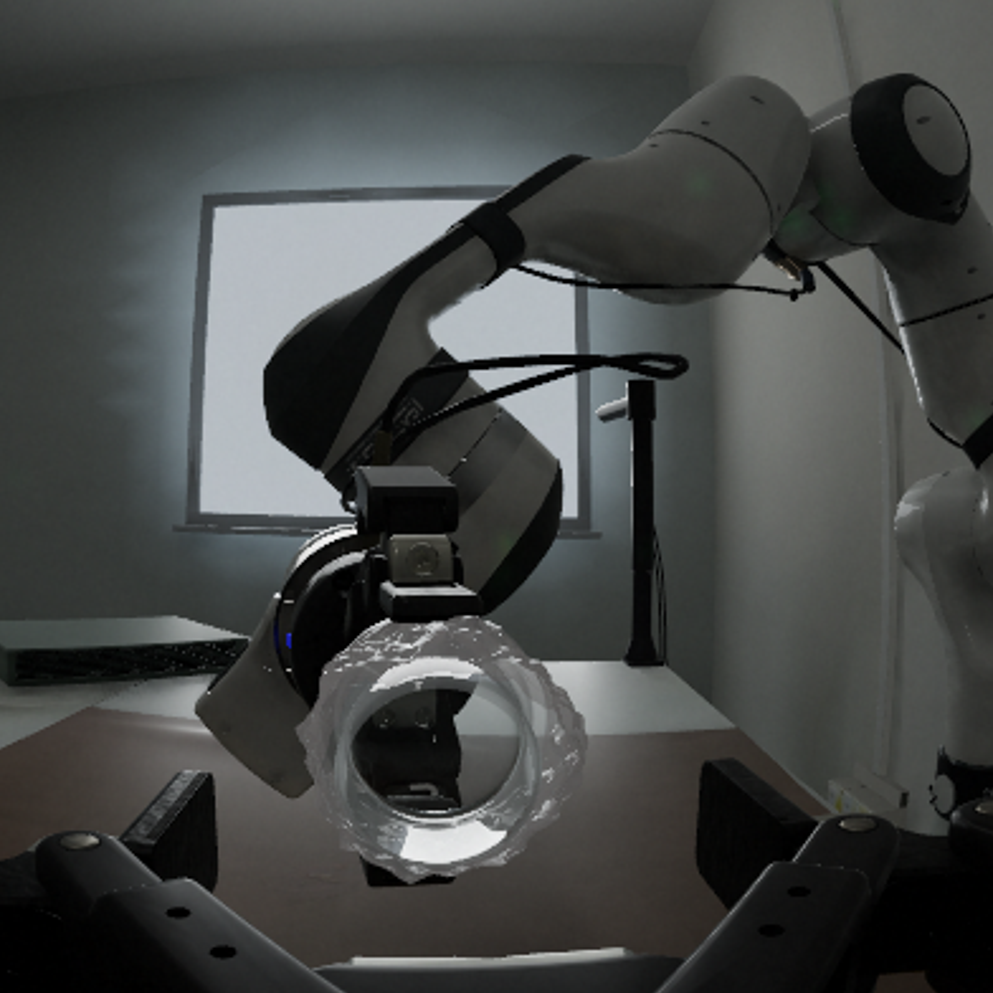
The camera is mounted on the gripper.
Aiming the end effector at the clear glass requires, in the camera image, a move up.
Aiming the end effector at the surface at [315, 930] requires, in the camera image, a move down.
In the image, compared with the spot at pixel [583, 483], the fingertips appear lower.
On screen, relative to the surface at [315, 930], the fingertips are higher.
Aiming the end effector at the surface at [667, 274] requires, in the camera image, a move up.
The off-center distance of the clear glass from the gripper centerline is 0.6 cm to the right.
